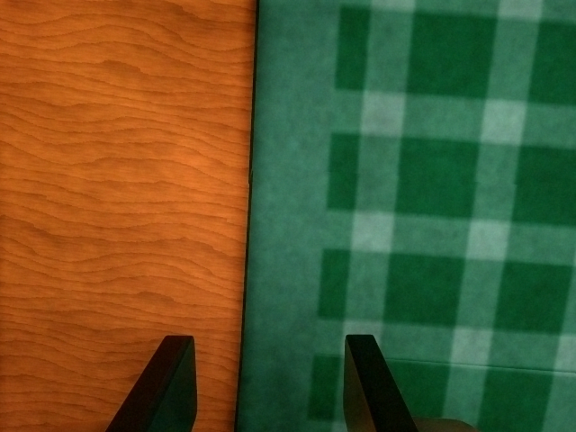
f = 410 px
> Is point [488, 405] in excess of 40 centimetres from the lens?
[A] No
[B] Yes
[A] No
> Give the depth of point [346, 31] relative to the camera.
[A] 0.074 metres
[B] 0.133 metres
[B] 0.133 metres
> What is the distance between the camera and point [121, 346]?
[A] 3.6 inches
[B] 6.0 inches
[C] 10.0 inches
[B] 6.0 inches
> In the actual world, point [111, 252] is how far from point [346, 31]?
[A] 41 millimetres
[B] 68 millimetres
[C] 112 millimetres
[C] 112 millimetres
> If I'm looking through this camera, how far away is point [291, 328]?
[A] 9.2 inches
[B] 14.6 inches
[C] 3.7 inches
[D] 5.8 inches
[D] 5.8 inches
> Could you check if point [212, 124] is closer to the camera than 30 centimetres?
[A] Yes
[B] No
[A] Yes
